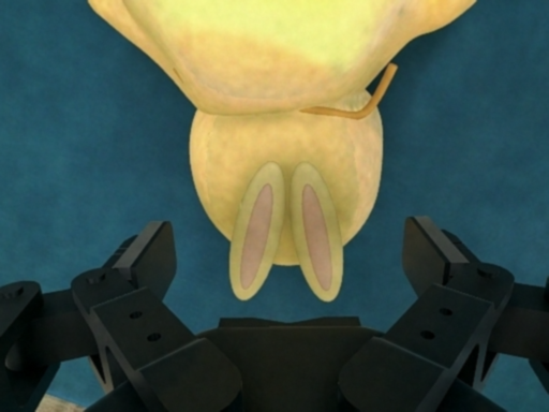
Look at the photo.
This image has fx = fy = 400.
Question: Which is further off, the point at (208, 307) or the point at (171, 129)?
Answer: The point at (208, 307).

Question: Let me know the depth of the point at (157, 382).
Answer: 60 millimeters.

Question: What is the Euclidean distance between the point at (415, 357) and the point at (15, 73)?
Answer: 243 millimeters.

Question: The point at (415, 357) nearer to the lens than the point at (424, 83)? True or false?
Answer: True.

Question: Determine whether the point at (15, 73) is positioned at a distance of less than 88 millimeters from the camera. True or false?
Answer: False.

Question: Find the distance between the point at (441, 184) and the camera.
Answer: 232 millimeters.

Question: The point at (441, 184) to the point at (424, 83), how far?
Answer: 58 millimeters.

